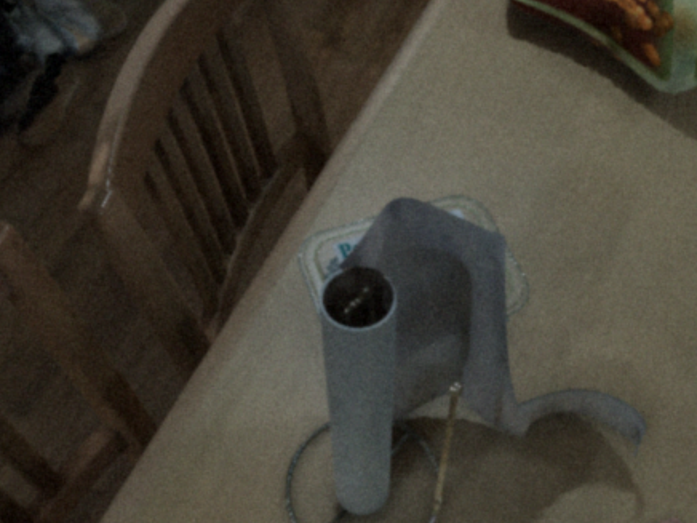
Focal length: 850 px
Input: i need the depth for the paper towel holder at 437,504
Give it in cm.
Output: 65.2 cm
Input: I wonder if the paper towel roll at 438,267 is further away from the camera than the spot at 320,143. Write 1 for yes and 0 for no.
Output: 0
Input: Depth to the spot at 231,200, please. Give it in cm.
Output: 107.8 cm
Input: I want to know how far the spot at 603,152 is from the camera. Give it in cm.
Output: 90.3 cm
